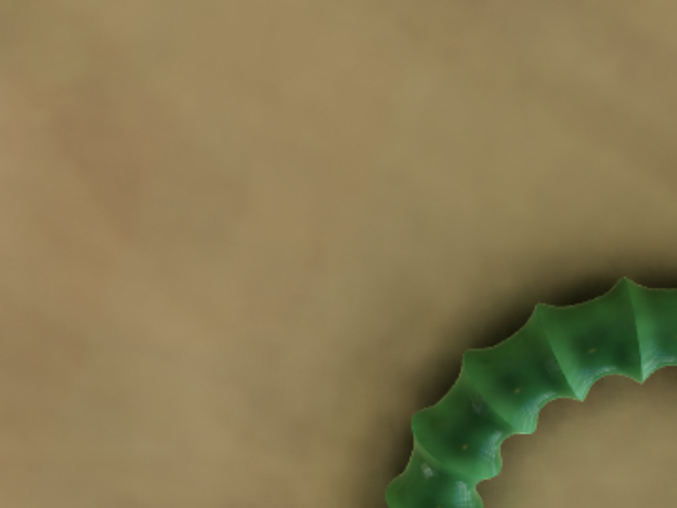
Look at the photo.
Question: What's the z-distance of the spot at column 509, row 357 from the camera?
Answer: around 15.1 cm

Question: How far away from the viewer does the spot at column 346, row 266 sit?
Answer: around 15.5 cm

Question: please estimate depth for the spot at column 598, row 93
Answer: around 14.6 cm

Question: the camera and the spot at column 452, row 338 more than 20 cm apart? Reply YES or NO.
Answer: NO

